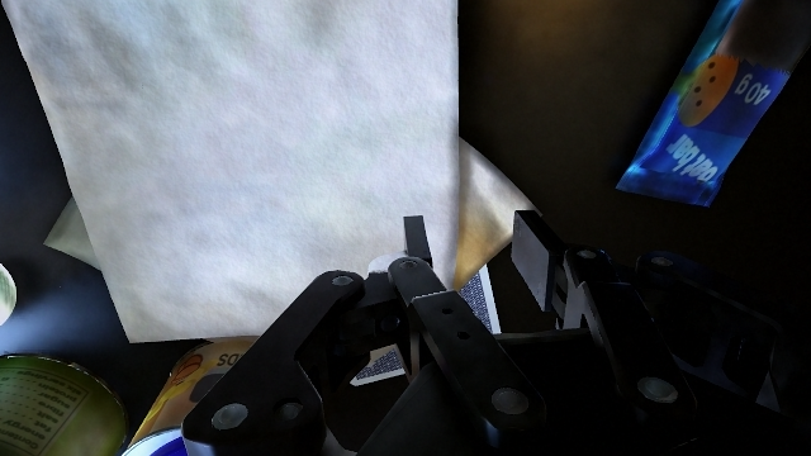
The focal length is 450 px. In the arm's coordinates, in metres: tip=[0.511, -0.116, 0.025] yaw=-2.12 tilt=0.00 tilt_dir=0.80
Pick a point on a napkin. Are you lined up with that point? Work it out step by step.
Napkin: pixel (482, 203)
Going straight down, the gripper lands at: (452, 201)
Gap right in the picture ~ 0.015 m
Gap up in the picture ~ -0.003 m
Picture right, in the arm's axes = (cos(yaw), sin(yaw)) = (cos(-2.12), sin(-2.12)) = (-0.522, -0.853)
Picture up, in the arm's axes = (-sin(yaw), cos(yaw)) = (0.853, -0.522)
Move = gap right * picture right + gap up * picture up = 0.015 * (-0.522, -0.853) + (-0.003) * (0.853, -0.522) = (-0.010, -0.011) m
New position = tip + move = (0.511, -0.116) + (-0.010, -0.011) = (0.501, -0.127) m
Length of the move = sqrt((-0.010)**2 + (-0.011)**2) = 0.015 m
Lined up (within 0.02 m)? 0.015 < 0.02, so yes
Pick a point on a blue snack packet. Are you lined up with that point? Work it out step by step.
Blue snack packet: pixel (693, 150)
Going straight down, the gripper lands at: (452, 201)
Gap right in the picture ~ 0.104 m
Gap up in the picture ~ 0.021 m
Picture right, in the arm's axes = (cos(yaw), sin(yaw)) = (cos(-2.12), sin(-2.12)) = (-0.522, -0.853)
Picture up, in the arm's axes = (-sin(yaw), cos(yaw)) = (0.853, -0.522)
Move = gap right * picture right + gap up * picture up = 0.104 * (-0.522, -0.853) + 0.021 * (0.853, -0.522) = (-0.036, -0.100) m
New position = tip + move = (0.511, -0.116) + (-0.036, -0.100) = (0.475, -0.216) m
Length of the move = sqrt((-0.036)**2 + (-0.100)**2) = 0.106 m
Lined up (within 0.02 m)? 0.106 >= 0.02, so no
